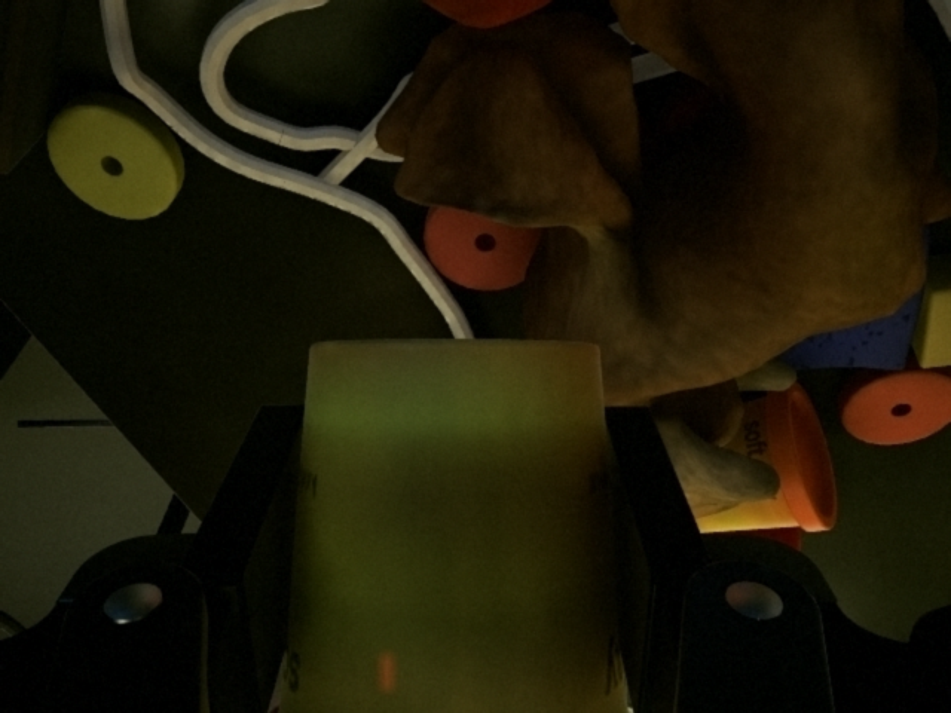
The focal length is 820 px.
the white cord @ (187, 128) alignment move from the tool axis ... left 77 mm, up 28 mm
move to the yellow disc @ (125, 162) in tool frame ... left 100 mm, up 16 mm, forward 140 mm
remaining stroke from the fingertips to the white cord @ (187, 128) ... 129 mm
